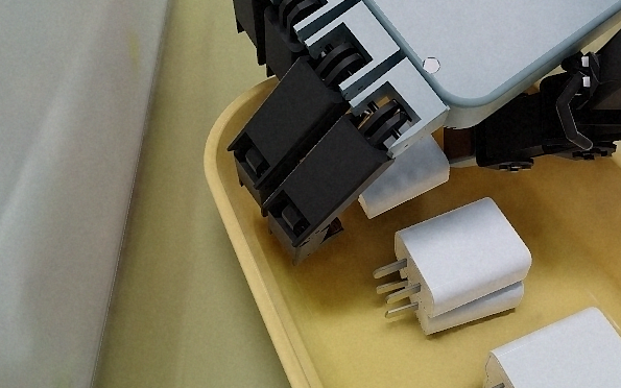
Question: What's the spatial distance between the surface at (181,89) and the white plug near (439,272)? (Unit: centimeters) Round it.
Answer: Approx. 23 centimetres

Question: The surface at (499,56) nearer to the lens than the white plug near (439,272)? (yes/no)
Answer: Yes

Question: From this vantage point, how far off is the surface at (516,373)? (Unit: centimeters) Round it.
Answer: Approx. 20 centimetres

